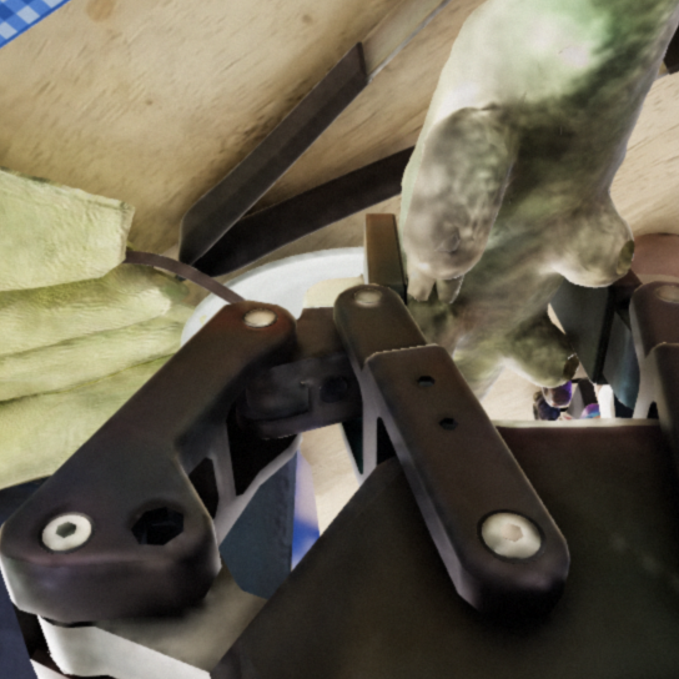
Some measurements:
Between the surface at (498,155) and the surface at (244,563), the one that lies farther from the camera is the surface at (244,563).
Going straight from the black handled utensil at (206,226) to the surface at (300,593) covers 23.0 cm.
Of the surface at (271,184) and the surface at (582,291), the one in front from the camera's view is the surface at (582,291).
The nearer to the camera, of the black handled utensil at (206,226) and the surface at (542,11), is the surface at (542,11).
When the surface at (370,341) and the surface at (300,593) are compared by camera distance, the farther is the surface at (370,341).
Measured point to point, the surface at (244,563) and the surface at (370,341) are 31.9 cm apart.
